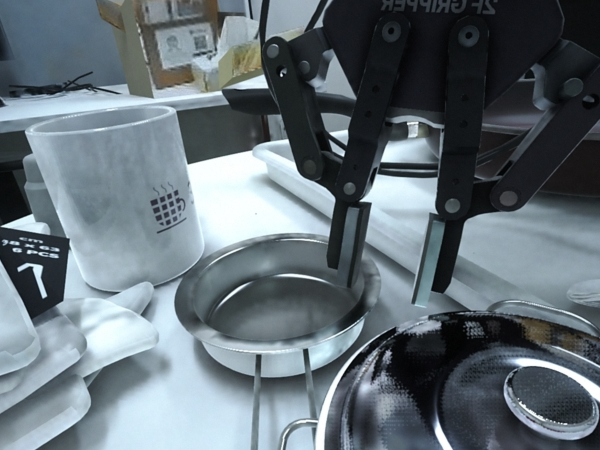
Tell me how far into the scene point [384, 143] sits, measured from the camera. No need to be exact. About 16 centimeters.
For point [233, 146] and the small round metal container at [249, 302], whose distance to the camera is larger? Point [233, 146].
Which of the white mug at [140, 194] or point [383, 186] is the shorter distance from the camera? The white mug at [140, 194].
